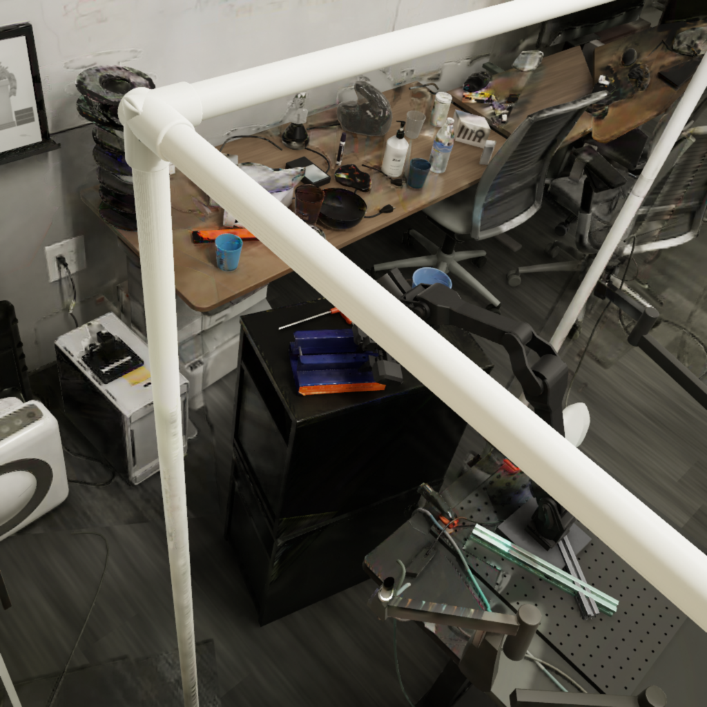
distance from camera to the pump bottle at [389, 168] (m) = 2.6
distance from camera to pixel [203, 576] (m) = 2.3
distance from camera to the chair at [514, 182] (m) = 2.8
